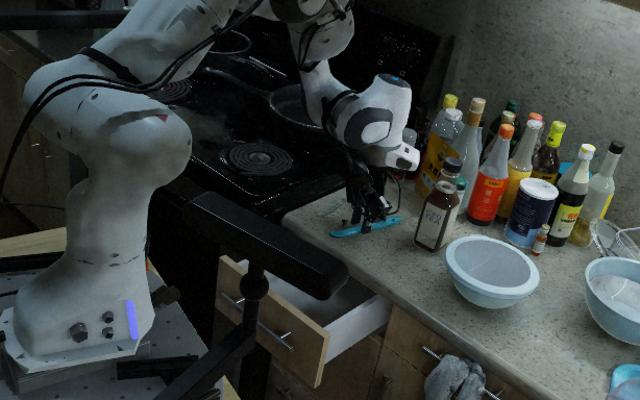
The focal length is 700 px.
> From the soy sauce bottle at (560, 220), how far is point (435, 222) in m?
approx 0.32 metres
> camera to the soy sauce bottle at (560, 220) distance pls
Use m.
Looks like 1.58 metres.
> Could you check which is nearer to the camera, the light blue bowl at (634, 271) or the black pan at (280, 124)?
The light blue bowl is closest.
